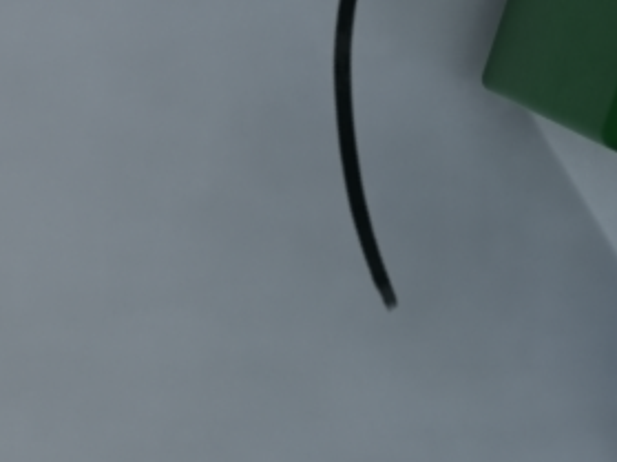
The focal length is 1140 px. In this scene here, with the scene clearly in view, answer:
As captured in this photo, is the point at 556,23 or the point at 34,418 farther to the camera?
the point at 34,418

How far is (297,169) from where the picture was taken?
147 mm

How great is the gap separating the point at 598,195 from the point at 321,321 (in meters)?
0.04

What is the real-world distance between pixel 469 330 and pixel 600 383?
2.0 cm

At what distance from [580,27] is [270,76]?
4.4 centimetres

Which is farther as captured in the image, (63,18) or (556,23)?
(63,18)

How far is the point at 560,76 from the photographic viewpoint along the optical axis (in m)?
0.11

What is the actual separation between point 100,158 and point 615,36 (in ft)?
0.23

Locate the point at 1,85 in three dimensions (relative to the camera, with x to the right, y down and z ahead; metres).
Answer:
(-0.038, -0.018, 0.141)

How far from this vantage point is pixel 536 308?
0.504 ft

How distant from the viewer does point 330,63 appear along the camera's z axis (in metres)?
0.14

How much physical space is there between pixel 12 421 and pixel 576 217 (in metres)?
0.08

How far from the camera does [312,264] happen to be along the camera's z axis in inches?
5.89

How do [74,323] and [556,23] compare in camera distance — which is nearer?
[556,23]

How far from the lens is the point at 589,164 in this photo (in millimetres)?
150

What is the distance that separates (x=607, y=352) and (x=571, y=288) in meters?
0.01

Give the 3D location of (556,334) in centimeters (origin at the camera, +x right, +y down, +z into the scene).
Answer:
(3.3, 1.4, 15.5)

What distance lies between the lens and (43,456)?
0.15m

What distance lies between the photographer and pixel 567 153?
5.87 inches

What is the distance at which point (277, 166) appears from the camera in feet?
0.48

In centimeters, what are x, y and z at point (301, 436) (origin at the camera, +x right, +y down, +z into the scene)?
(-0.1, 2.8, 15.5)
